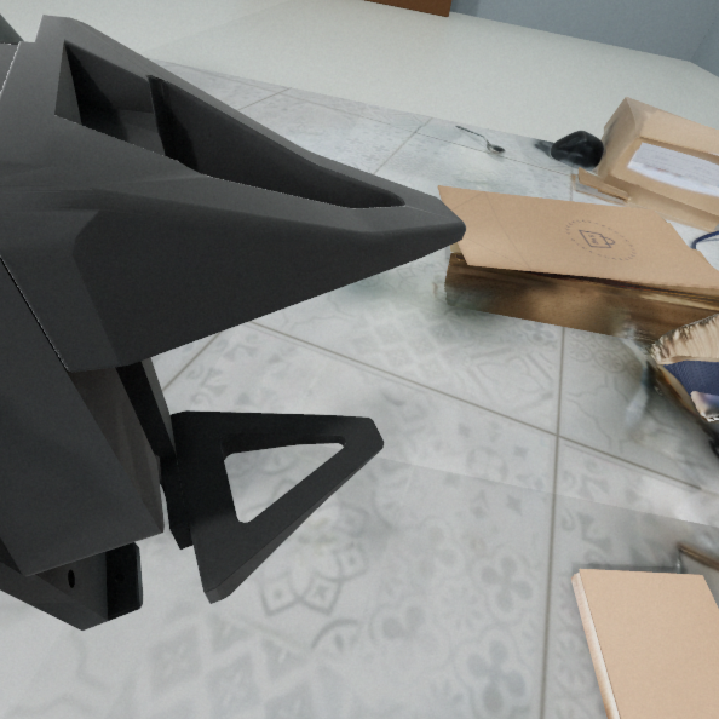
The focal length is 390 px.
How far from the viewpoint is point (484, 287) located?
64.6 centimetres

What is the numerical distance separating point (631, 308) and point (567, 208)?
290 millimetres

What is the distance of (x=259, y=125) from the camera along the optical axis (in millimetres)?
83

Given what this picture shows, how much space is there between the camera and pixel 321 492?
5.36 inches

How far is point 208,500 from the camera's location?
0.131 m

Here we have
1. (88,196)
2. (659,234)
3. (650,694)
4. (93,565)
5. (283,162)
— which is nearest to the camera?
(88,196)

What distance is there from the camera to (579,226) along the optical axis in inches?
30.13

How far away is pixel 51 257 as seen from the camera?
0.115ft

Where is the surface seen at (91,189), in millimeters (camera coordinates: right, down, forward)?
(-23, -14, 35)

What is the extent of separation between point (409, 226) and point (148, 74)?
0.051 m

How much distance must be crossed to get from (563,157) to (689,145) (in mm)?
366

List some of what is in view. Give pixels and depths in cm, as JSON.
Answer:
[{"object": "brown cardboard box", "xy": [643, 162], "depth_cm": 96.8}, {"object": "brown paper bag", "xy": [499, 234], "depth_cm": 69.9}]

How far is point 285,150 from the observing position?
0.080 meters

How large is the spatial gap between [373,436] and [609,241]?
0.796 m

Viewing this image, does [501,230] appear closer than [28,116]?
No

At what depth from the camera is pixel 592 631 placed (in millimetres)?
343

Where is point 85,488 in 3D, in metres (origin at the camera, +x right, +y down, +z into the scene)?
(-0.043, 0.021, 0.062)

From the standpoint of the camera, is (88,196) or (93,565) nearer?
(88,196)
